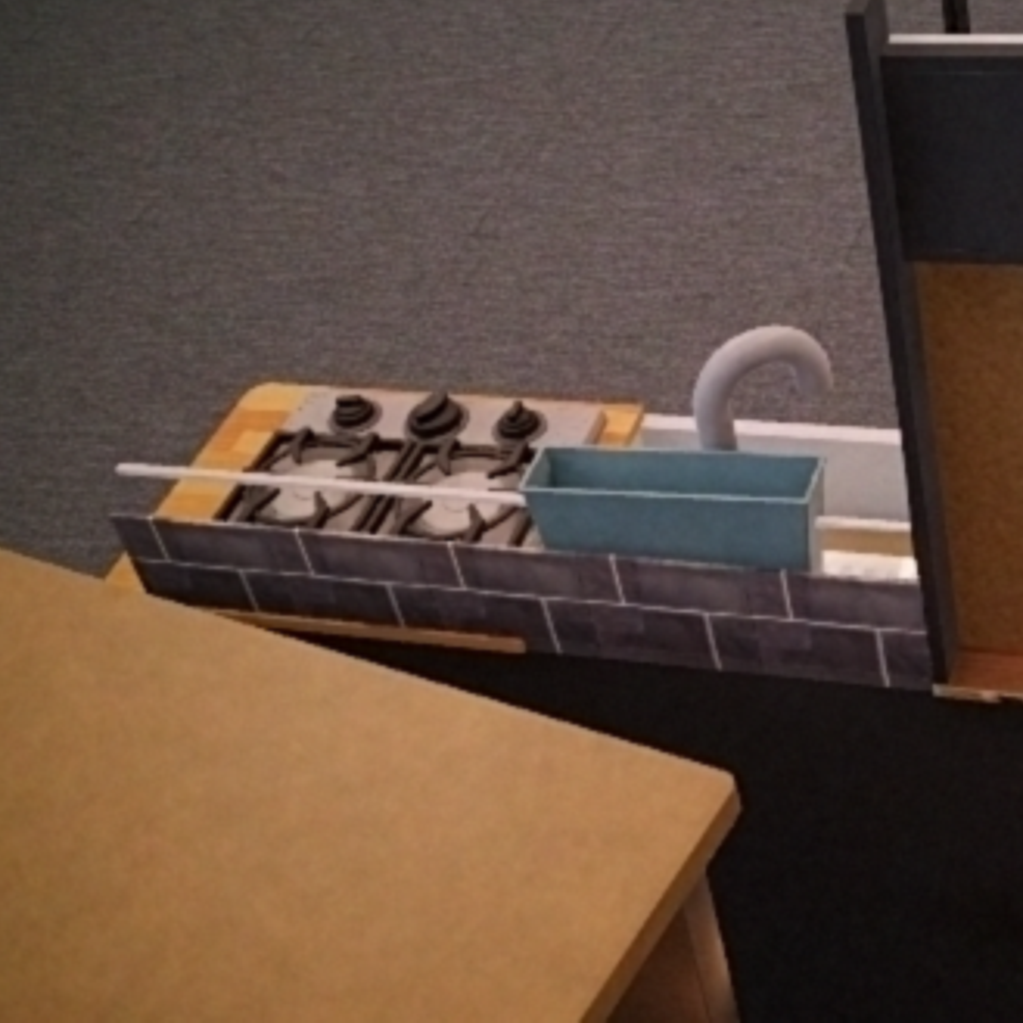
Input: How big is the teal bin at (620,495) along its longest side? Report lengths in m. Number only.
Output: 0.21
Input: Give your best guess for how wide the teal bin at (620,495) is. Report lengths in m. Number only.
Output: 0.08
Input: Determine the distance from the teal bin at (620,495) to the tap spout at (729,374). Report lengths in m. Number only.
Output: 0.11
